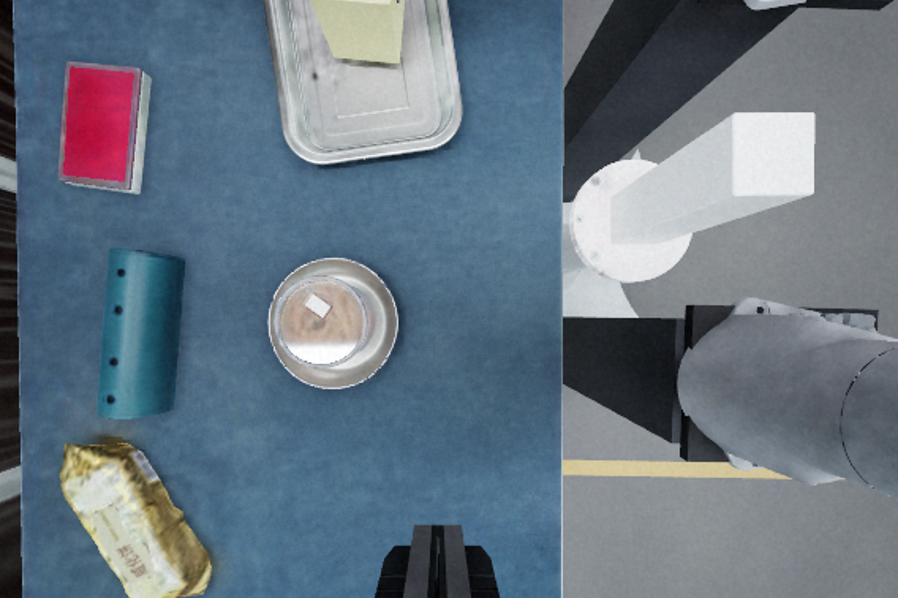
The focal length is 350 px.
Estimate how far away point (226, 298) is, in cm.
37.5
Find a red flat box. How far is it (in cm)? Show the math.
Pixel: (94, 89)
Opposite edges: (97, 187), (109, 65)
Size in the image = √((109 - 97)² + (187 - 65)²) = 123 px
Actual size ≈ 12.6 cm
Depth = focal length × actual size / size in the image = 350 × 12.6 / 123 = 35.9 cm
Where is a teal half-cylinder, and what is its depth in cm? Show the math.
Pixel: (133, 389)
Opposite edges: (134, 417), (147, 251)
Size in the image = √((147 - 134)² + (417 - 251)²) = 167 px
Actual size ≈ 16.4 cm
Depth = focal length × actual size / size in the image = 350 × 16.4 / 167 = 34.4 cm
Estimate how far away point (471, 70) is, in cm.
37.4
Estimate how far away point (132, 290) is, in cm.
33.4
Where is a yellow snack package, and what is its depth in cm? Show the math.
Pixel: (166, 546)
Opposite edges: (84, 444), (183, 597)
Size in the image = √((183 - 84)² + (597 - 444)²) = 182 px
Actual size ≈ 18.6 cm
Depth = focal length × actual size / size in the image = 350 × 18.6 / 182 = 35.8 cm
